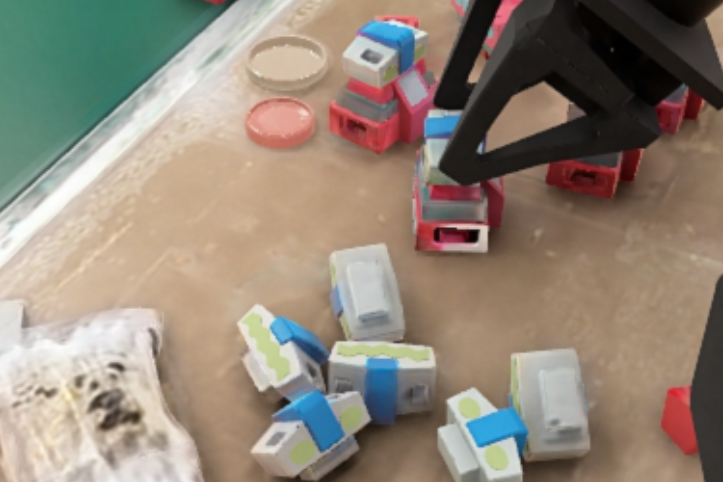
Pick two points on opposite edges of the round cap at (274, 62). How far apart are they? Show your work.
True size ≈ 4.1 cm
Endpoints: (245, 62), (327, 62)
Size in pixels = 327 - 245 = 82 px
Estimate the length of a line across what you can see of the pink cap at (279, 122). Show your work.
True size ≈ 3.2 cm
Endpoints: (245, 122), (314, 122)
Size in pixels = 314 - 245 = 69 px
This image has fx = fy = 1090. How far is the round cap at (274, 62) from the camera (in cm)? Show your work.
Distance from the camera = focal length × true size / size in pixels = 1090 × 4.1 / 82 = 54.5 cm
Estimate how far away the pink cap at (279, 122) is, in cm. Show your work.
Distance from the camera = focal length × true size / size in pixels = 1090 × 3.2 / 69 = 50.6 cm
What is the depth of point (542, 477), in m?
0.369
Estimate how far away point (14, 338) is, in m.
0.413
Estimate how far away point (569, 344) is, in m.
0.412
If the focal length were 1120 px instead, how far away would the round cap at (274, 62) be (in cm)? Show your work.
Distance from the camera = focal length × true size / size in pixels = 1120 × 4.1 / 82 = 56.0 cm
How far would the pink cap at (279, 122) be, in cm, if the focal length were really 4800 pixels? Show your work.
Distance from the camera = focal length × true size / size in pixels = 4800 × 3.2 / 69 = 222.6 cm
